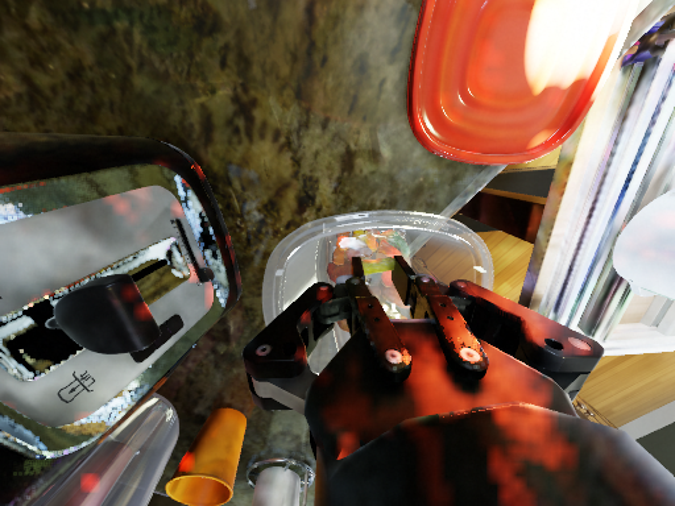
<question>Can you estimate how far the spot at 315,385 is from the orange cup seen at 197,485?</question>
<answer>Approx. 40.0 cm.</answer>
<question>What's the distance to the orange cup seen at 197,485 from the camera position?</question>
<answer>Approx. 29.2 cm.</answer>
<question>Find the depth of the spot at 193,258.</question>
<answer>Approx. 17.3 cm.</answer>
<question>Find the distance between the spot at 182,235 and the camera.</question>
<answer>Approx. 16.5 cm.</answer>
